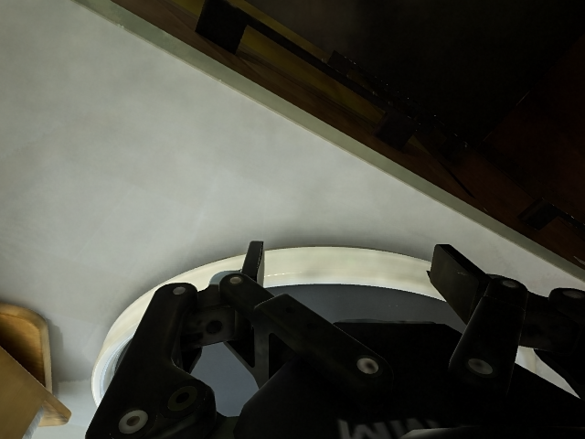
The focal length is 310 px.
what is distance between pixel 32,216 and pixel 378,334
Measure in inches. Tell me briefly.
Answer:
Just about 10.1 inches.
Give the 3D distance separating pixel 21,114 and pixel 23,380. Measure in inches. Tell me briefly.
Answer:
Around 10.3 inches.
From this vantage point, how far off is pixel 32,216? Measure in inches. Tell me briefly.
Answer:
About 9.0 inches.
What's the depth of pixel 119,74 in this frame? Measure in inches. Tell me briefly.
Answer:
Somewhere near 6.9 inches.
